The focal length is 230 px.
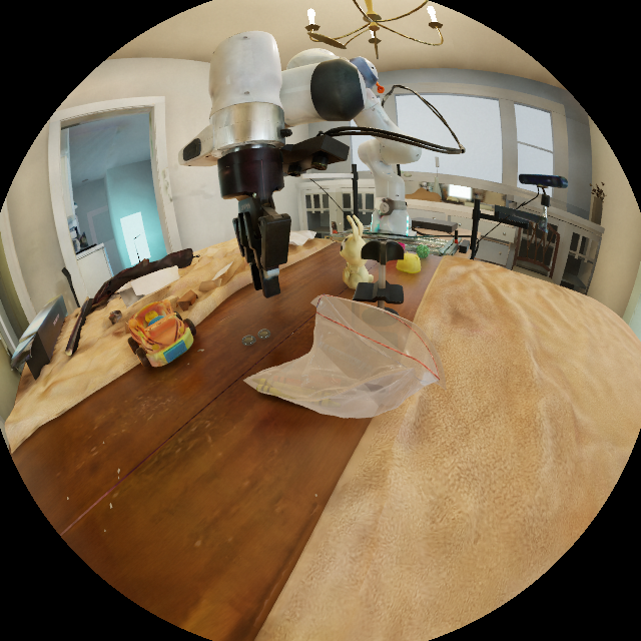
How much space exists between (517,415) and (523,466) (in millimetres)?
56

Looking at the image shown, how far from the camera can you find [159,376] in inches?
9.68

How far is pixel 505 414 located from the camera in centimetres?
15.8

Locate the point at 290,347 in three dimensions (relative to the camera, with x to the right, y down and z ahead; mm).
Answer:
(-37, 33, 288)

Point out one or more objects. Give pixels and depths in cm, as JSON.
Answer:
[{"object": "long box", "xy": [57, 298], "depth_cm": 39.9}, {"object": "orange toy car", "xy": [152, 328], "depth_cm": 23.3}, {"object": "long white paper package", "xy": [140, 290], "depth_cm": 35.8}, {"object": "translucent plastic bag", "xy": [350, 359], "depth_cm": 19.4}, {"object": "cream rabbit toy", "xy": [349, 275], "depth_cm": 40.9}, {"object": "black clamp", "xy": [383, 246], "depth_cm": 20.5}]

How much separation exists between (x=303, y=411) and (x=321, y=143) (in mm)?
273

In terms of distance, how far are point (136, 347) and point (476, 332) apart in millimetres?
484

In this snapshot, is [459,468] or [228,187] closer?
[459,468]

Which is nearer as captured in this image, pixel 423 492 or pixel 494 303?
pixel 423 492

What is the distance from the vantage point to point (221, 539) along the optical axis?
0.10 metres

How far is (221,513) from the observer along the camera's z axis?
0.12 m

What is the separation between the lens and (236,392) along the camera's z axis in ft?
0.74

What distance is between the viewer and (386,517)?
0.10m

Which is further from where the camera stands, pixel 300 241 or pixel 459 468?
pixel 300 241

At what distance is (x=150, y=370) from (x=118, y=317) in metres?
0.26

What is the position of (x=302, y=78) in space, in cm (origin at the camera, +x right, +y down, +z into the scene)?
(-2.2, -29.8, 17.5)

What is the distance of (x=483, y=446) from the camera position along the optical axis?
13.9 centimetres

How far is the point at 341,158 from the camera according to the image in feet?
0.72
